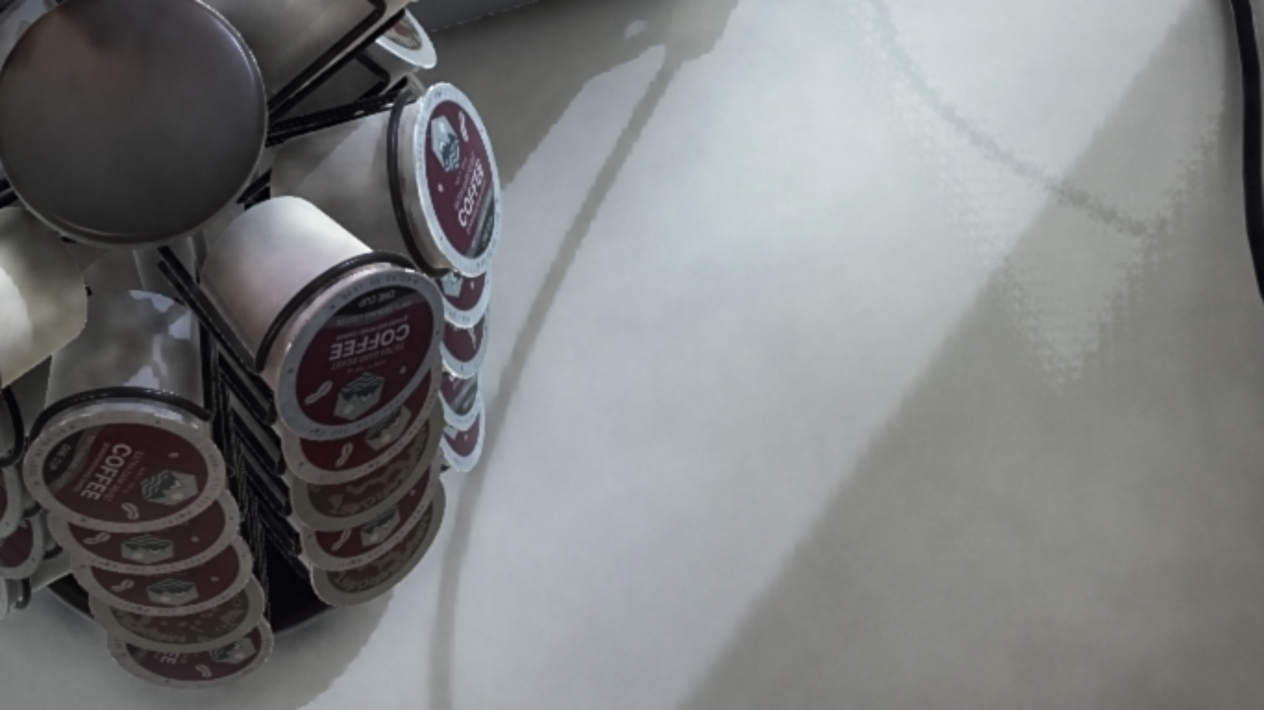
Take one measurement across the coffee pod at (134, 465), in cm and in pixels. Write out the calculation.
True size ≈ 5.0 cm
Edge pixels: (22, 465), (225, 465)
Size in the image = 225 − 22 = 203 px
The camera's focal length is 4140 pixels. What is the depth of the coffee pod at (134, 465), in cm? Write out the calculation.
Distance from the camera = focal length × true size / size in the image = 4140 × 5.0 / 203 = 102.0 cm
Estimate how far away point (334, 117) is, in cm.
106.2
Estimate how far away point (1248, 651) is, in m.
1.321
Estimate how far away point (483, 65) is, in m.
1.367
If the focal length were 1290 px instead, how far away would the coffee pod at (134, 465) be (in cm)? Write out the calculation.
Distance from the camera = focal length × true size / size in the image = 1290 × 5.0 / 203 = 31.8 cm
